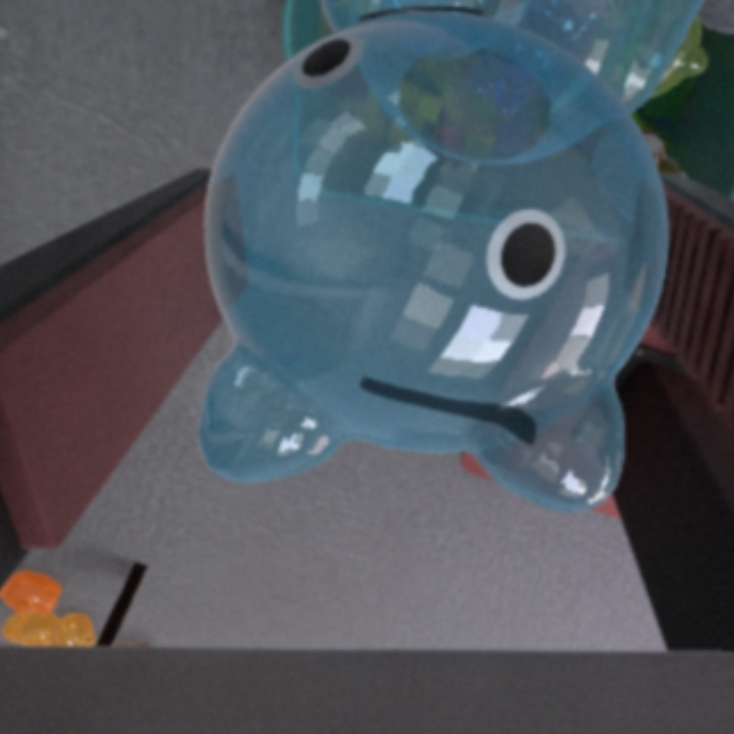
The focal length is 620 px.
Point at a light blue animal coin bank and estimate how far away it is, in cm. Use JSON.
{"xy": [416, 153], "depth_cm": 7.4}
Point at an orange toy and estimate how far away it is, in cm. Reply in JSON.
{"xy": [30, 589], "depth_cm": 115.6}
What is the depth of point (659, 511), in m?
0.74
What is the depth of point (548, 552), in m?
1.18
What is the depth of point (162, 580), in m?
1.22
